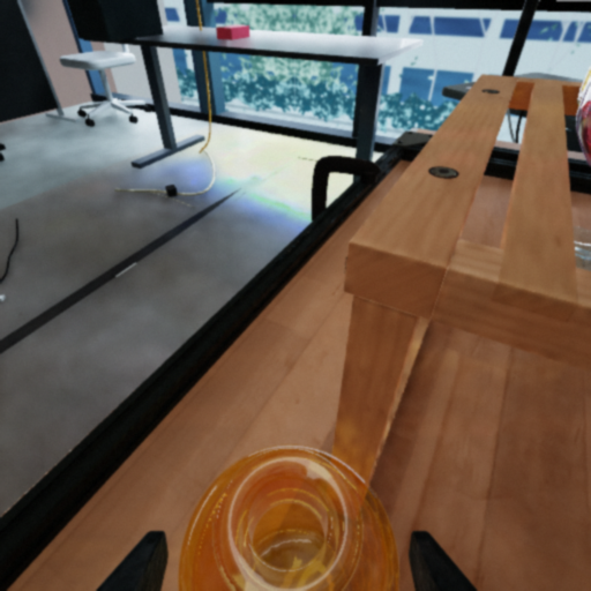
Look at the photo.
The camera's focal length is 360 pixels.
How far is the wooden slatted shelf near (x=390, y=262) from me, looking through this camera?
Roughly 8.9 cm

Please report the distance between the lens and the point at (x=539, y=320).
Roughly 7.9 cm

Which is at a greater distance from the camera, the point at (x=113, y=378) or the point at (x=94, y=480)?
The point at (x=113, y=378)

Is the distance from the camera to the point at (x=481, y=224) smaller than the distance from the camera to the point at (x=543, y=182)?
No

